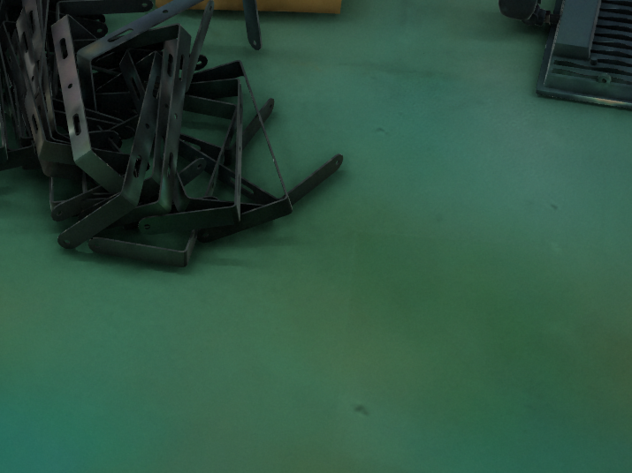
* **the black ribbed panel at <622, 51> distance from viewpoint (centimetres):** 312
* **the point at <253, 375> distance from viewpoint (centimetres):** 285
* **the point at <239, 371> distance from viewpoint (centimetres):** 286
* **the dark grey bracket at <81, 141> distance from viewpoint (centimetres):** 294
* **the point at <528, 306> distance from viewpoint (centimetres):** 292
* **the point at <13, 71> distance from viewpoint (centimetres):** 304
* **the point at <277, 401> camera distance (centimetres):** 284
